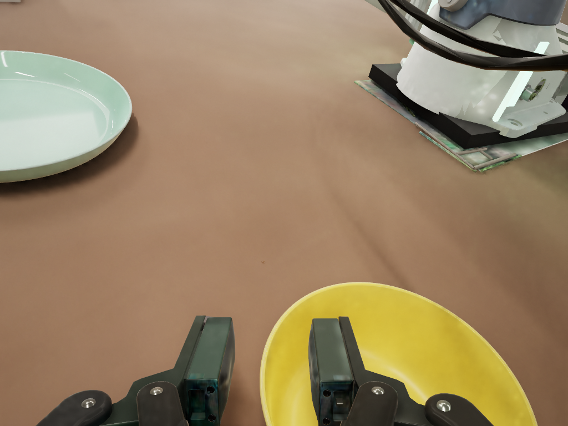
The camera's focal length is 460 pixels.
The estimated depth of point (247, 138) from the camera is 41.6 cm.
Between point (363, 206) and point (283, 11), the object deeper in the scene is point (283, 11).
Going straight from point (467, 282) to point (247, 138) covers 22.2 cm.
Measured from the camera, point (467, 282) is 32.4 cm away.
Seen from the camera, point (554, 212) lies at a depth of 42.3 cm.
Measured point to point, point (363, 206) and point (283, 11) are 49.8 cm apart.
Looking at point (455, 104) and point (314, 420), the one further back is point (455, 104).
